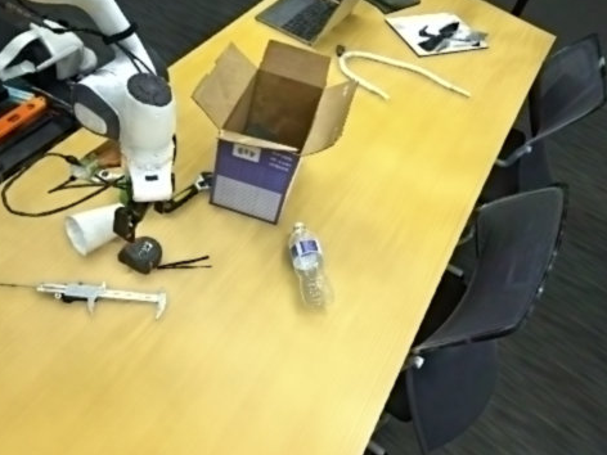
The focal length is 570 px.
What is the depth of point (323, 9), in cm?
202.9
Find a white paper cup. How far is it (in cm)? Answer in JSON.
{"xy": [79, 229], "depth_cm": 118.7}
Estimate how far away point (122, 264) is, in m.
1.17
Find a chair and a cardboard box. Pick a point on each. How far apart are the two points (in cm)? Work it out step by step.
Chair: at (507, 231), depth ≈ 135.0 cm
Cardboard box: at (287, 77), depth ≈ 132.0 cm
Offset in the image plane ≈ 63.0 cm
Depth offset = 135.0 - 132.0 = 3.0 cm
Straight-line distance = sqrt(offset in the image plane^2 + depth offset^2) = sqrt(63.0^2 + 3.0^2) = 63.1 cm
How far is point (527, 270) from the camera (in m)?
1.17
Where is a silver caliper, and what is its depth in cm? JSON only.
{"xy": [81, 294], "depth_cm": 108.7}
